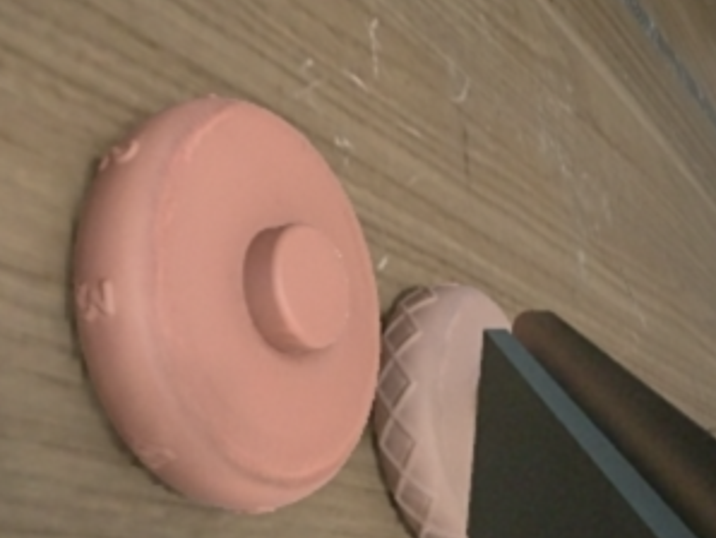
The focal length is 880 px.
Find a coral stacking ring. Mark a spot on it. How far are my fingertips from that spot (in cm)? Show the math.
Where the fingertips would meet: pixel (207, 431), depth ≈ 7.8 cm
Coral stacking ring: pixel (215, 210), depth ≈ 16.5 cm
Ahead = object depth − fingertip depth = 16.5 − 7.8 = 8.7 cm
Right of the fingertips ≈ -0.1 cm
Down from the fingertips ≈ -2.2 cm
Straight-line distance = √(ahead² + right² + down²) = √(8.7² + (-0.1)² + (-2.2)²) = 9.0 cm
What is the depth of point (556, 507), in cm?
5.9
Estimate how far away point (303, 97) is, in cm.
23.0
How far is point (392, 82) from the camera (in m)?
0.271
